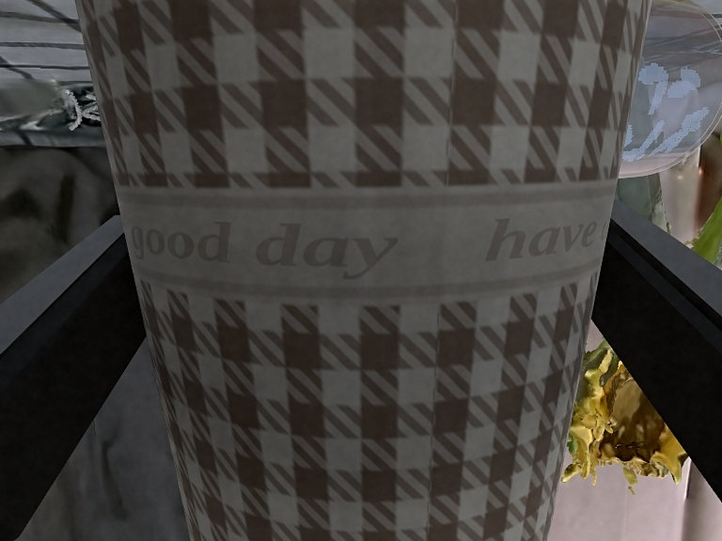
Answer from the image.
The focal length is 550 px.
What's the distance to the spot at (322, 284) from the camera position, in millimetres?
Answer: 46 millimetres
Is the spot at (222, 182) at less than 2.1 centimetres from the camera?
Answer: no
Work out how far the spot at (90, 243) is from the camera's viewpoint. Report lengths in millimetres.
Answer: 73 millimetres
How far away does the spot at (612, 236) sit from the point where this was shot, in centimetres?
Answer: 7.1 centimetres
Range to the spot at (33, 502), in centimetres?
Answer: 4.9 centimetres
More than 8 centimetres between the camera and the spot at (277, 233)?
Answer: no
